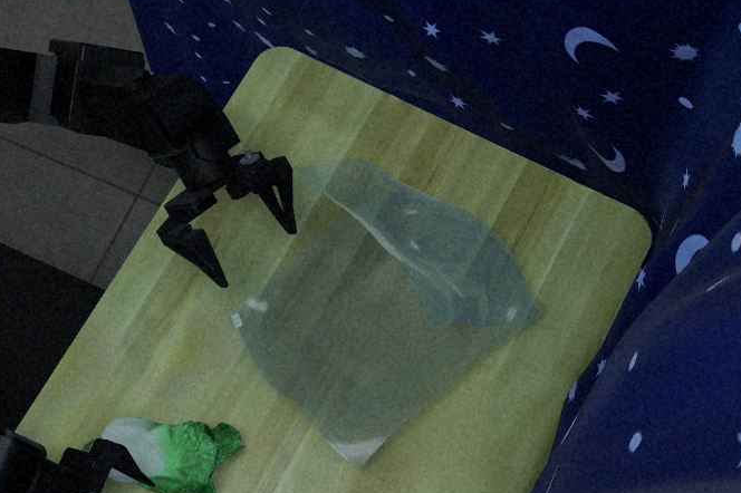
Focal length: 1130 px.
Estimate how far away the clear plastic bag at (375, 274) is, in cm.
143.0
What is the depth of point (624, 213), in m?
1.500
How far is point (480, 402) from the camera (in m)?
1.417
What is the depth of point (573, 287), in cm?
146.6
